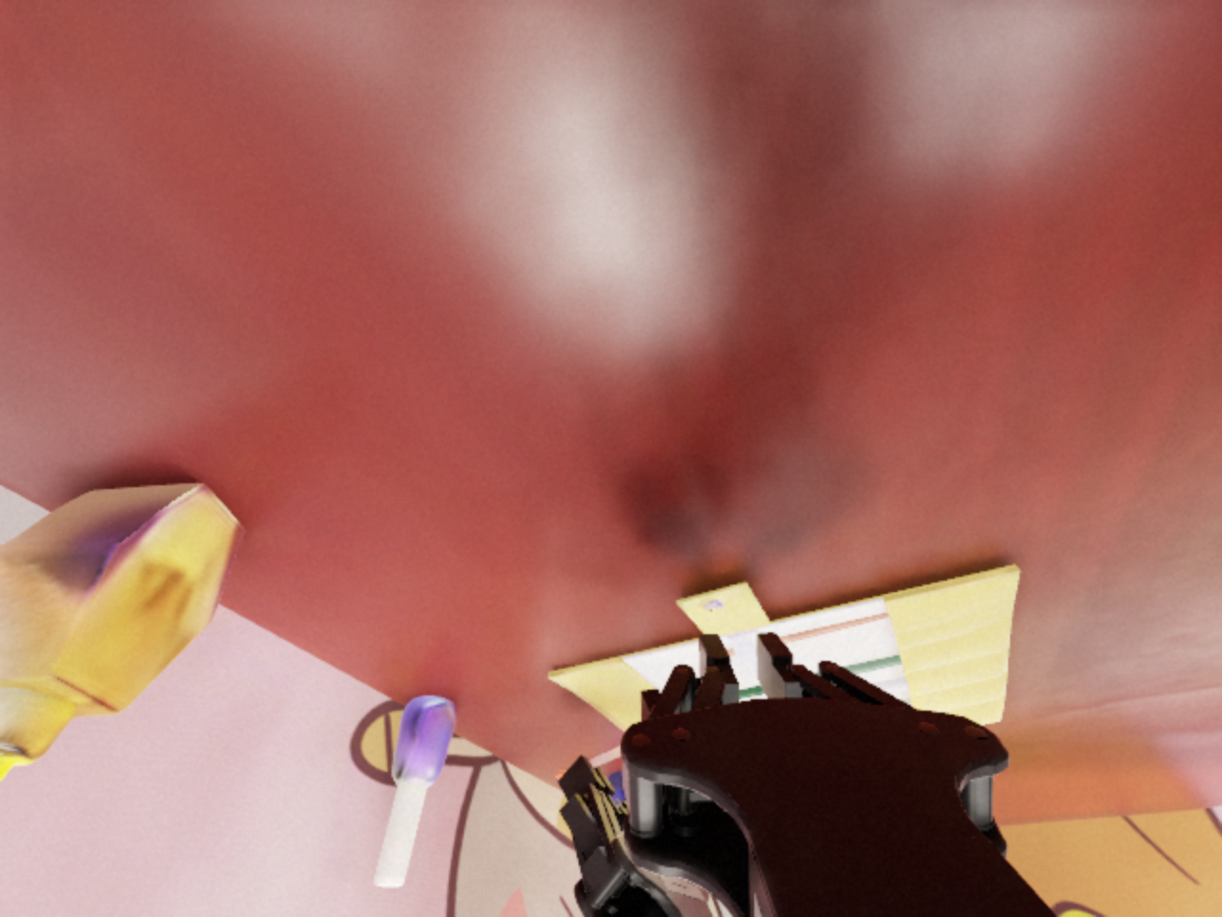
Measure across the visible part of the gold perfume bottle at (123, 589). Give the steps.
True size: about 7.1 cm
Edge pixels: (123, 489), (123, 710)
Size in pixels = 710 - 489 = 221 px
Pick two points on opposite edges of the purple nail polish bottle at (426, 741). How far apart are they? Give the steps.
True size: about 2.8 cm
Edge pixels: (399, 736), (448, 746)
Size in pixels = sqrt((448 - 399)^2 + (746 - 736)^2) = 50 px
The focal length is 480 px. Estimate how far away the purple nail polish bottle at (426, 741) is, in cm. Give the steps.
Depth = focal length * true size / size in pixels = 480 * 2.8 / 50 = 26.9 cm
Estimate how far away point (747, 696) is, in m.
0.28
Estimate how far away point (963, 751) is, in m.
0.11
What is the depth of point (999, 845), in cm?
11.0
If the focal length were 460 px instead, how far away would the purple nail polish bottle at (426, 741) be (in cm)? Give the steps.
Depth = focal length * true size / size in pixels = 460 * 2.8 / 50 = 25.8 cm
